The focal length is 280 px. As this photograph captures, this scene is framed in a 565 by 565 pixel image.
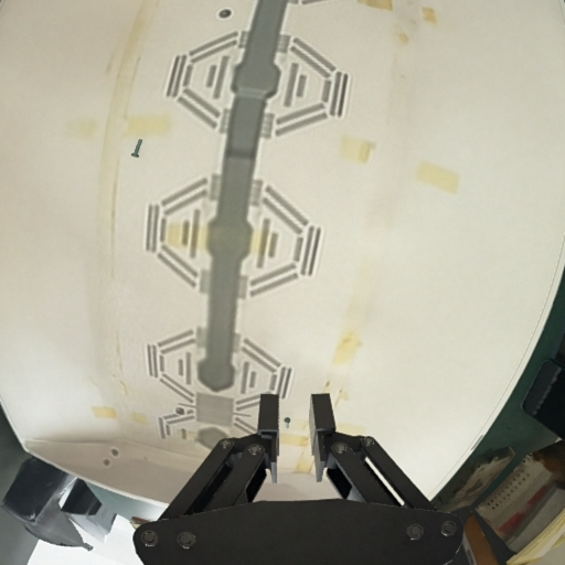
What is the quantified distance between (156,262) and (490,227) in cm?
18.5

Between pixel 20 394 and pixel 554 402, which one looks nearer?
pixel 20 394

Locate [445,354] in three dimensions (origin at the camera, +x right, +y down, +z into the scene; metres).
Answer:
(0.099, 0.044, 0.147)

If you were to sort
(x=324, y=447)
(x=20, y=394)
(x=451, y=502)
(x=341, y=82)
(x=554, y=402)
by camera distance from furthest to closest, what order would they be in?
(x=451, y=502) → (x=554, y=402) → (x=20, y=394) → (x=341, y=82) → (x=324, y=447)

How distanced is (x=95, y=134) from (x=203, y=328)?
5.08 inches

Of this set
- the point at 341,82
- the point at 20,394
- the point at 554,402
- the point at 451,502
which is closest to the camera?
the point at 341,82

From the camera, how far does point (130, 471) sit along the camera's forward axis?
0.583ft

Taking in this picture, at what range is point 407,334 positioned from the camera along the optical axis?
0.151 meters

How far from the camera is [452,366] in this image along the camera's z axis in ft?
0.485

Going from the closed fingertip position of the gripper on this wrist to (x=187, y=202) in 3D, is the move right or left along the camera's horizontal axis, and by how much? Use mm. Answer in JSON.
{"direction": "left", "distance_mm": 54}

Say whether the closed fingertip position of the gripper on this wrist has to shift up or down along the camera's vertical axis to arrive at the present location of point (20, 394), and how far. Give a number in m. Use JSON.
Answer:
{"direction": "down", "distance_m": 0.038}

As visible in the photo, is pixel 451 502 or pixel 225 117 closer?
pixel 225 117

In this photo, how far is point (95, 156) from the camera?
122 mm

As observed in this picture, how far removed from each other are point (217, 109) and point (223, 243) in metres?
0.069

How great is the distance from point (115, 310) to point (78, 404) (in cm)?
9.8

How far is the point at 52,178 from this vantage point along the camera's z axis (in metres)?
0.116

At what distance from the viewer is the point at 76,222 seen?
130 mm

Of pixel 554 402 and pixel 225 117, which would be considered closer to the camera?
pixel 225 117

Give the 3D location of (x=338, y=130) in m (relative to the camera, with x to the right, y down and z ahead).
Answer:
(0.028, -0.075, 0.124)

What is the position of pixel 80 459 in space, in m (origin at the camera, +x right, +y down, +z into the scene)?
(-0.182, 0.159, 0.171)

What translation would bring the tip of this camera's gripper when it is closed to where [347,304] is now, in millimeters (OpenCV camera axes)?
(31, -42, 38)

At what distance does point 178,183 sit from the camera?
0.130m

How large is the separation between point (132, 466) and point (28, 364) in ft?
0.392

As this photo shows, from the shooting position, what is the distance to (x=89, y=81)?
103 millimetres

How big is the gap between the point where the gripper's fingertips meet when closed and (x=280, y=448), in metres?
0.105

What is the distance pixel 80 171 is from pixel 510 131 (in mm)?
242

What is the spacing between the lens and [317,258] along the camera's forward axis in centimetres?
14.4
